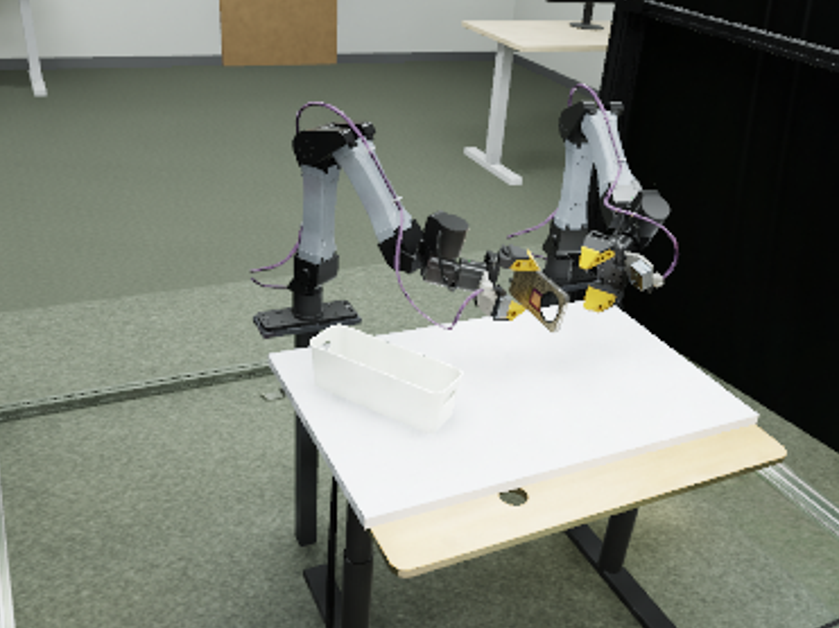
1. What size is the long white plastic bin along its longest edge?
0.27 metres
2. Determine whether the long white plastic bin is wider than 0.1 metres.
yes
